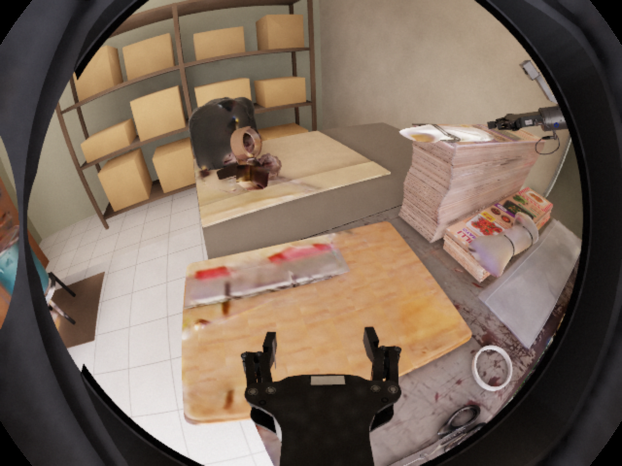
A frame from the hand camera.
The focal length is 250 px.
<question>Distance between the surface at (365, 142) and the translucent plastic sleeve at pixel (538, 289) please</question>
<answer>approx. 919 millimeters</answer>
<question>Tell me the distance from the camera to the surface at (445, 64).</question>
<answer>approx. 1256 millimeters</answer>
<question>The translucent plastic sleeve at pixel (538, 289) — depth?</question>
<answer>approx. 387 millimeters</answer>
